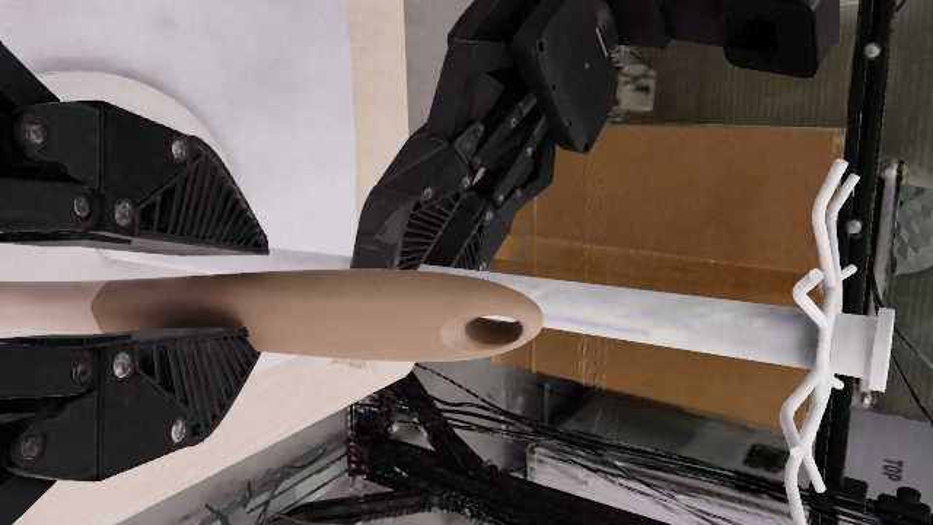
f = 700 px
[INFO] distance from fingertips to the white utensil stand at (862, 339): 18.3 centimeters
